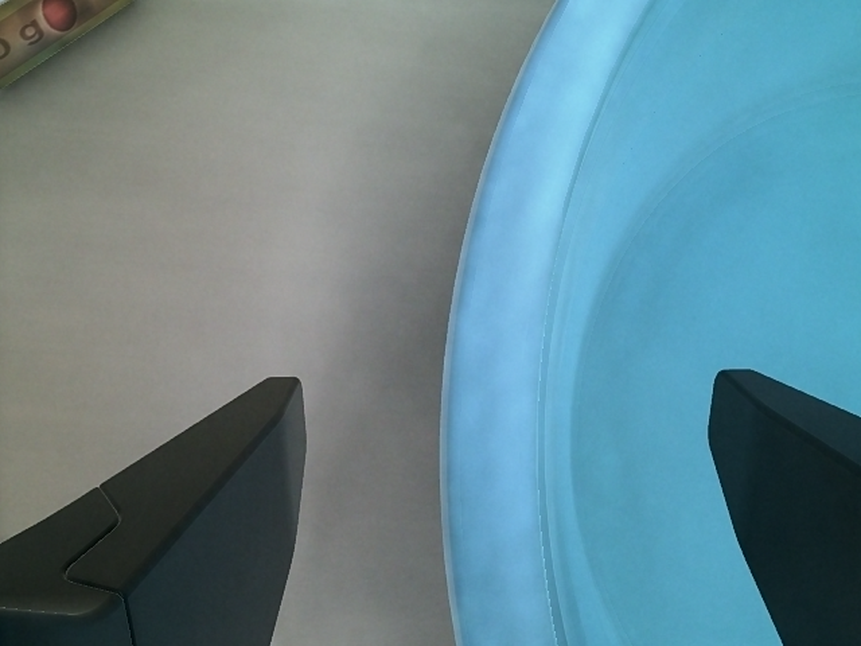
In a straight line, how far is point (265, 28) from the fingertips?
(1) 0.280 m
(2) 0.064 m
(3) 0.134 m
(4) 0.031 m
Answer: 3
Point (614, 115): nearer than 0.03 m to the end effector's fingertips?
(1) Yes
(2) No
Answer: 2
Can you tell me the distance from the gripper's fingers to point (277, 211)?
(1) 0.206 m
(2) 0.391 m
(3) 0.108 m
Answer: 3
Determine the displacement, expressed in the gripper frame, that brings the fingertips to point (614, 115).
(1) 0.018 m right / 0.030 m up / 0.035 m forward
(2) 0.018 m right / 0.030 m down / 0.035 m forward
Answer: 1
